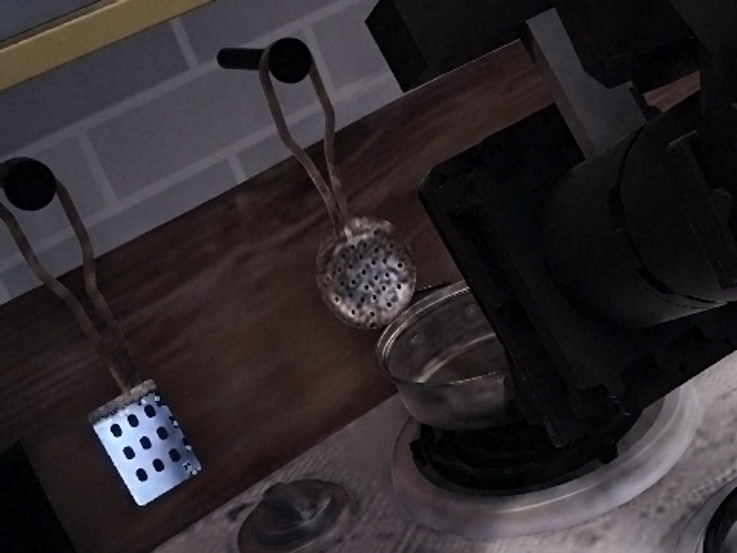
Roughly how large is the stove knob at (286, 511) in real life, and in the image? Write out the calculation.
True size ≈ 3.9 cm
Endpoints: (250, 523), (336, 495)
Apparent size = √((336 - 250)² + (523 - 495)²) = 90 px
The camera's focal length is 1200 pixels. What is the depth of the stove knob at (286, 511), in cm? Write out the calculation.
Distance = focal length · true size / apparent size = 1200 · 3.9 / 90 = 52.0 cm
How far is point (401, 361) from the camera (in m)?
0.549
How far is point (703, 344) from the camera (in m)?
0.395
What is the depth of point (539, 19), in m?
0.356
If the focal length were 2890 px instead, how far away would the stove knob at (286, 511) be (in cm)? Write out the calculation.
Distance = focal length · true size / apparent size = 2890 · 3.9 / 90 = 125.2 cm
